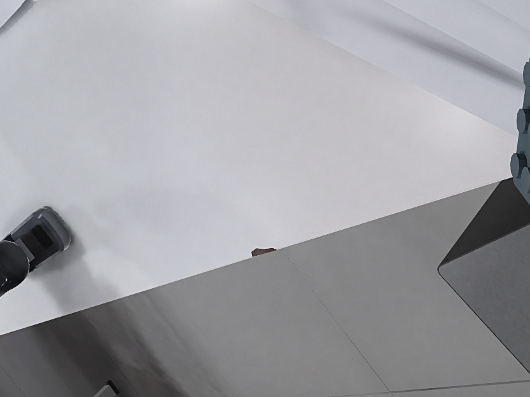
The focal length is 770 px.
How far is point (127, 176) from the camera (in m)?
0.395
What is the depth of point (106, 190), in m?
0.417
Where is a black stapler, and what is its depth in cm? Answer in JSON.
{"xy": [14, 259], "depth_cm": 45.4}
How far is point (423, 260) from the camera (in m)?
1.332
